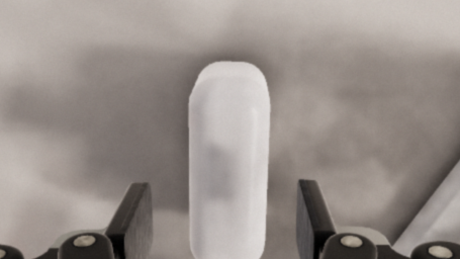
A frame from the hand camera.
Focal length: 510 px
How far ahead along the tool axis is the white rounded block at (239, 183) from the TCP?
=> The white rounded block at (239, 183): 0.7 inches.
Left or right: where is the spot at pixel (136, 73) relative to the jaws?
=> Easy: left.
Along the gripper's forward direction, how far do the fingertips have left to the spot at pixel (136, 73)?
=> 2.8 inches.
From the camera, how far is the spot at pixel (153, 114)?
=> Its depth is about 9.1 inches.
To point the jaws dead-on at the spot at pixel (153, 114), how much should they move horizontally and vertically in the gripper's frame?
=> Move the gripper 1.4 inches left and 0.5 inches up.
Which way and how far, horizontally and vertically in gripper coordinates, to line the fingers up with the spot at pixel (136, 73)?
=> To line the gripper up with the spot at pixel (136, 73) in its own frame, it should move 1.6 inches left and 1.2 inches up.
